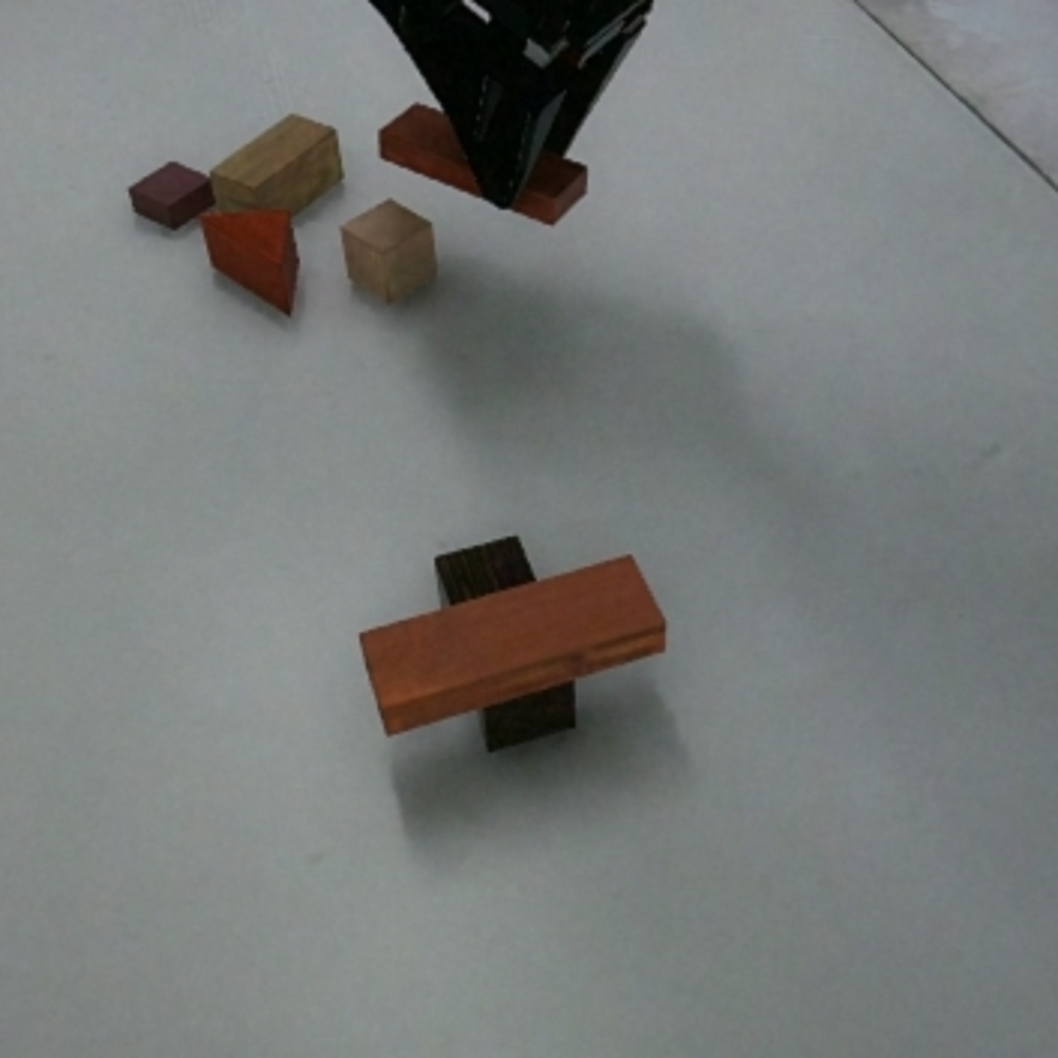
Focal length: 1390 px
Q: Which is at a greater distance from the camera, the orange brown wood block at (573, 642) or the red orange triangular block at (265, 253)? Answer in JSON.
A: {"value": "red orange triangular block"}
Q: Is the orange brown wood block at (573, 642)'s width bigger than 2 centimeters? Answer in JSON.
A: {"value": true}
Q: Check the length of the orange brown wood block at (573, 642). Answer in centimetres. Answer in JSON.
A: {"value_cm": 8.8}
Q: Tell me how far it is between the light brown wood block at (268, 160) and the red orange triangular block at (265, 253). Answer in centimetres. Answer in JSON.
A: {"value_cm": 7.3}
